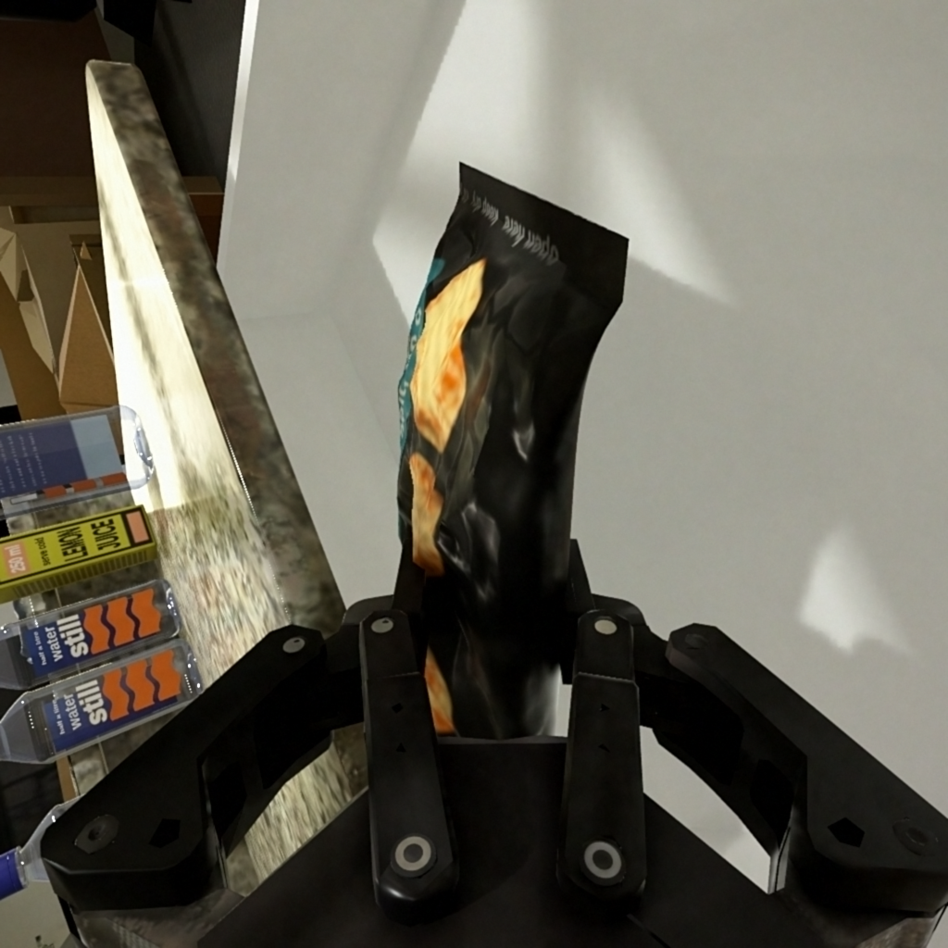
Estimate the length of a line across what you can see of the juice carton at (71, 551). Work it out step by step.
Physical span ~ 5.9 cm
Edge pixels: (63, 523), (80, 581)
Span in the image = sqrt((80 - 63)**2 + (581 - 523)**2) = 60 px
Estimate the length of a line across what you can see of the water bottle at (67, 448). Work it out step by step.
Physical span ~ 6.8 cm
Edge pixels: (61, 414), (78, 501)
Span in the image = sqrt((78 - 61)**2 + (501 - 414)**2) = 89 px
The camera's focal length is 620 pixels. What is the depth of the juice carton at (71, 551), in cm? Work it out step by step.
Distance from the camera = focal length * physical span / span in the image = 620 * 5.9 / 60 = 61.0 cm
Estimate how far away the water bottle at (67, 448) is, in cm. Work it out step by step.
Distance from the camera = focal length * physical span / span in the image = 620 * 6.8 / 89 = 47.4 cm
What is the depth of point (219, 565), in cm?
34.4
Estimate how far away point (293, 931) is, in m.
0.08
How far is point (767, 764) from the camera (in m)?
0.12
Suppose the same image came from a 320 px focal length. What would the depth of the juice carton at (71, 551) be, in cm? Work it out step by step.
Distance from the camera = focal length * physical span / span in the image = 320 * 5.9 / 60 = 31.5 cm
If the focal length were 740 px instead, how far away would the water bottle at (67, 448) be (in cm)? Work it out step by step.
Distance from the camera = focal length * physical span / span in the image = 740 * 6.8 / 89 = 56.5 cm
